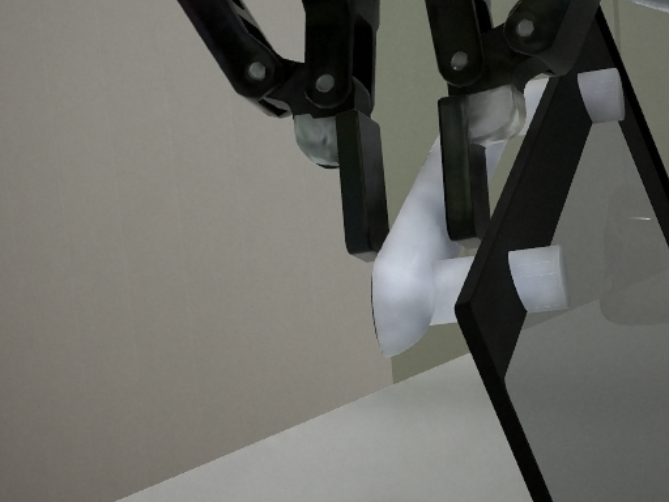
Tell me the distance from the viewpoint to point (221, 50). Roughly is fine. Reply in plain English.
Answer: I'd estimate 71 cm.
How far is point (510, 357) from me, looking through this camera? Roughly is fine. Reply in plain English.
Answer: Depth: 64 cm.
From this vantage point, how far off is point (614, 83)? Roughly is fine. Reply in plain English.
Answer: About 81 cm.
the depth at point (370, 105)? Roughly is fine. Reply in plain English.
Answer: Depth: 72 cm.
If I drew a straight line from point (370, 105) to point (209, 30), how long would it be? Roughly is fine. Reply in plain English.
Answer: About 5 cm apart.
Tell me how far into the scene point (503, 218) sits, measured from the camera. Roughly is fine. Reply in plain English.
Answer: 66 cm, roughly.
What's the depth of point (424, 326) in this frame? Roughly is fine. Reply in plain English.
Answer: Roughly 66 cm from the viewpoint.
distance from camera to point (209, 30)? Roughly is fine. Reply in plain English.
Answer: It's 71 cm away.
